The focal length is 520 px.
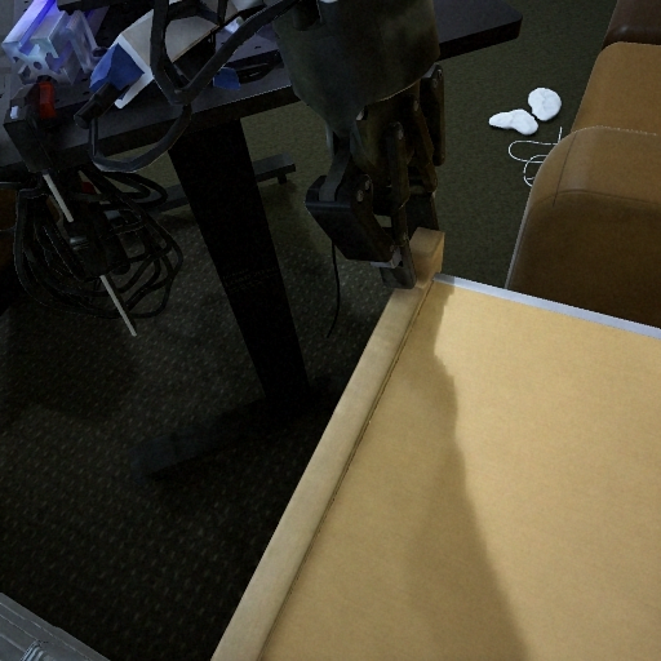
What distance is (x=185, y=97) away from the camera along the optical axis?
0.190 meters

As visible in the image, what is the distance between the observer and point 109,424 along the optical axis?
3.623 feet

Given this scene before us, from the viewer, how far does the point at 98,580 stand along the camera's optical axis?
91.1 centimetres

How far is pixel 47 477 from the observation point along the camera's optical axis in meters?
1.044

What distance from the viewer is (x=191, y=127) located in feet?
1.422

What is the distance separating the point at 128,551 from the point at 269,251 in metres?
0.640

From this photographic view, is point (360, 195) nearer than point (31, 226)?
Yes

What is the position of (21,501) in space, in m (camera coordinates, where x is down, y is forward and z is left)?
(0.337, 1.018, 0.610)

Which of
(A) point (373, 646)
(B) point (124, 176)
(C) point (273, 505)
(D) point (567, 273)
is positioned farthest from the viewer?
(C) point (273, 505)

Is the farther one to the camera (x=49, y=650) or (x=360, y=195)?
(x=49, y=650)

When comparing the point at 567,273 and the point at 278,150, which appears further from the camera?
the point at 278,150

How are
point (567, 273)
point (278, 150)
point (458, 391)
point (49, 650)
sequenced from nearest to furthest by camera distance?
point (458, 391)
point (49, 650)
point (567, 273)
point (278, 150)

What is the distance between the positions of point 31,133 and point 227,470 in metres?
0.763

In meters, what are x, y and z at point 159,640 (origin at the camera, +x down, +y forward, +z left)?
(0.507, 0.843, 0.279)

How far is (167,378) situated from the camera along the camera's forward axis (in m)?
1.160

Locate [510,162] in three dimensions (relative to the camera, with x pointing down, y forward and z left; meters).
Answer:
(-0.501, 1.536, -0.536)

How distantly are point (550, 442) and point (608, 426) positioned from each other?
3.2 cm

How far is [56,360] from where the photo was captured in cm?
122.6

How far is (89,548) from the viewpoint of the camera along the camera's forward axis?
0.948m

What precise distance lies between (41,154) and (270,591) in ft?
1.132

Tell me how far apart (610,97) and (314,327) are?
2.364 ft

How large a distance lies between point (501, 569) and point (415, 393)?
10.0 centimetres

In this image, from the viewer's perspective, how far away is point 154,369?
117.9cm
